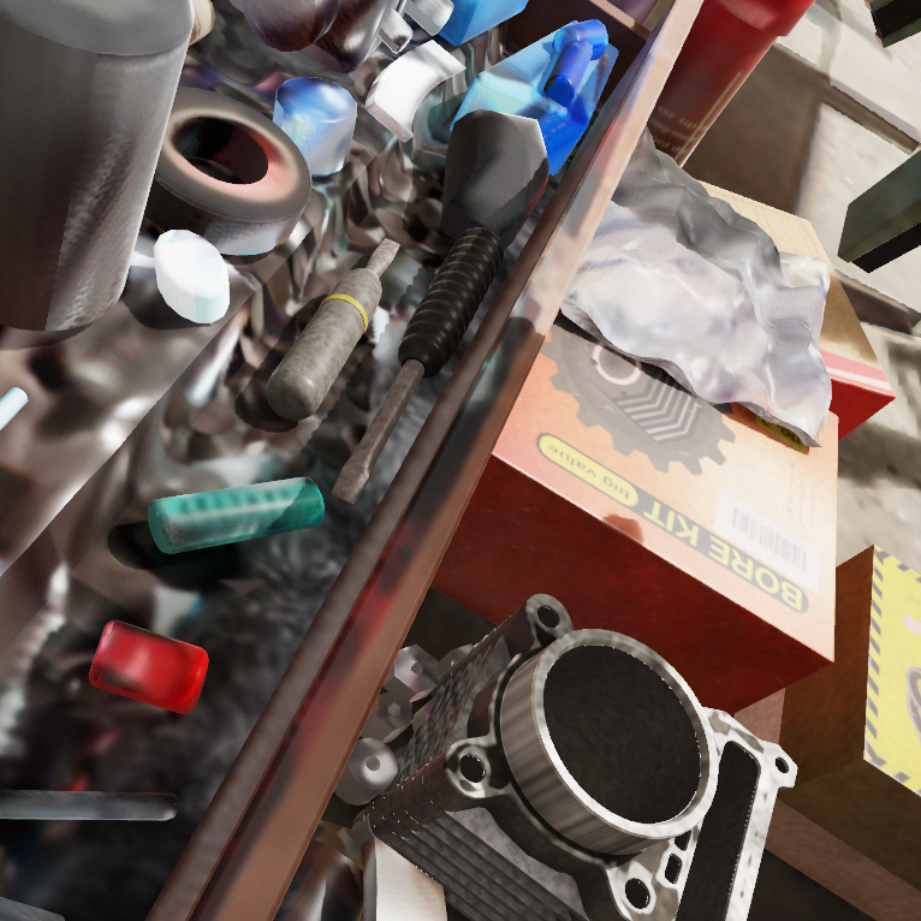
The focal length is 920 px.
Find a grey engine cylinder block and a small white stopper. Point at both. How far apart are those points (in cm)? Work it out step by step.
Grey engine cylinder block: at (617, 914), depth ≈ 28.3 cm
Small white stopper: at (195, 278), depth ≈ 28.5 cm
Offset in the image plane ≈ 23.6 cm
Depth offset = 28.5 − 28.3 = 0.2 cm
Distance = √(offset in the image plane² + depth offset²) = √(23.6² + 0.2²) = 23.6 cm
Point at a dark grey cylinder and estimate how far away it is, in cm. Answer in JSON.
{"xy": [49, 183], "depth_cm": 22.3}
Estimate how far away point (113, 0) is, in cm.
20.5
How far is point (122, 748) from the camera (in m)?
0.234
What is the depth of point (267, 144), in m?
0.328
